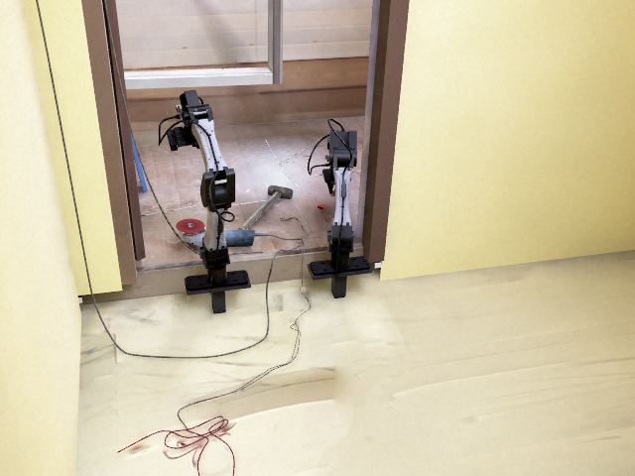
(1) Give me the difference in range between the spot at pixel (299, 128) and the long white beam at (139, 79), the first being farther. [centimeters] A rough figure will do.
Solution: My estimate is 82 cm.
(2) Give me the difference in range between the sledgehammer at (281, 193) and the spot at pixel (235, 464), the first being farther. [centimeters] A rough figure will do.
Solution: My estimate is 99 cm.
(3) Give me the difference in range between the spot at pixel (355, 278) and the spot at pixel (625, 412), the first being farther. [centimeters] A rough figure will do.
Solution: My estimate is 52 cm.
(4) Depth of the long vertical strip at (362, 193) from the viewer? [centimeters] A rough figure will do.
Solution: Somewhere near 256 cm.
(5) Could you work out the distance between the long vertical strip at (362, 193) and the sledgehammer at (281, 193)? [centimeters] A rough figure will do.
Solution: I get 48 cm.
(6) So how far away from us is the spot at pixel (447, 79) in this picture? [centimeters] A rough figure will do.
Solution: Maybe 229 cm.
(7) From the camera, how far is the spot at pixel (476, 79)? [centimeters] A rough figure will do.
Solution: Roughly 231 cm from the viewpoint.
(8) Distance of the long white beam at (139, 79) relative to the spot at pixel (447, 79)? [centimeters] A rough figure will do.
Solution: Somewhere around 114 cm.
